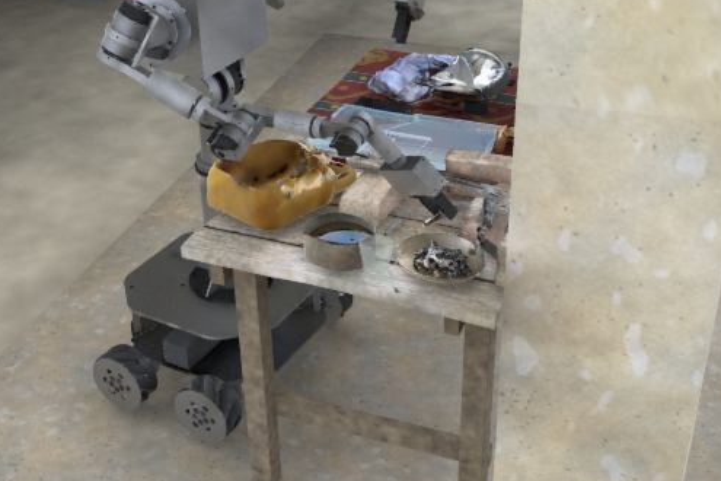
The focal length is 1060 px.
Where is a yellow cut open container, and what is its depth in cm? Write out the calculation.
Location: (235, 191)
Edges: (217, 209), (326, 157)
Apparent size = sqrt((326 - 217)**2 + (209 - 157)**2) = 121 px
Actual size ~ 29.9 cm
Depth = focal length * actual size / apparent size = 1060 * 29.9 / 121 = 261.9 cm
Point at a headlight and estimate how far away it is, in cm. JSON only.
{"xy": [468, 73], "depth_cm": 306.8}
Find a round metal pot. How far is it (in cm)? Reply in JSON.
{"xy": [331, 251], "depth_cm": 229.6}
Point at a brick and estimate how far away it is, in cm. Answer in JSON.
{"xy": [487, 171], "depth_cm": 256.5}
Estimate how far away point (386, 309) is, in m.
3.550
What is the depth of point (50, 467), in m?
2.915
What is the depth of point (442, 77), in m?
2.948
